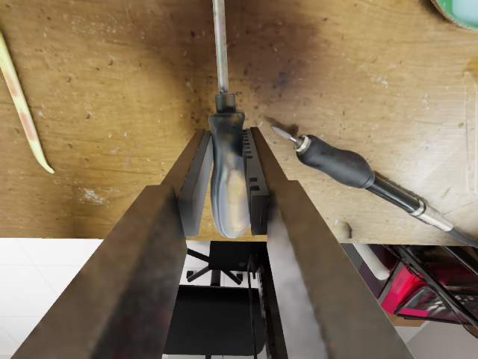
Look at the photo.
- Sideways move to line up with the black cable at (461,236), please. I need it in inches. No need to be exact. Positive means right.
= 9
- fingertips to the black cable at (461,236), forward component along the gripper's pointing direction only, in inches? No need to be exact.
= 2
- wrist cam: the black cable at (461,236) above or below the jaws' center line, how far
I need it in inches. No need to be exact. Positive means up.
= -5
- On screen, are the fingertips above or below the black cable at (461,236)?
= above
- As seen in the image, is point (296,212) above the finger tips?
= no
